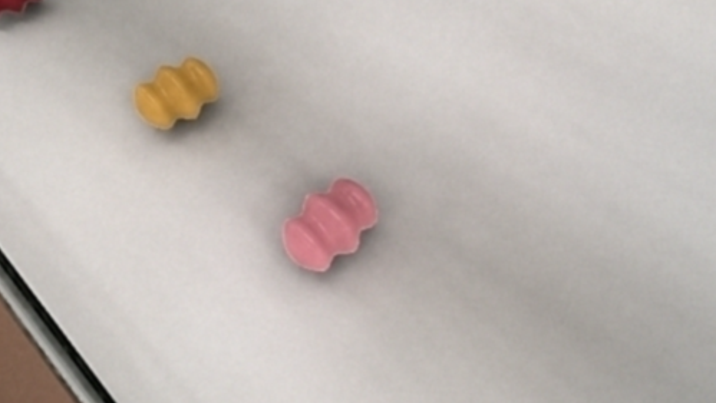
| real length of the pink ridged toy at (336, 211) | 3.6 centimetres |
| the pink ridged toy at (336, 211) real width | 2.5 centimetres |
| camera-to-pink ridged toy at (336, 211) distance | 12.6 centimetres |
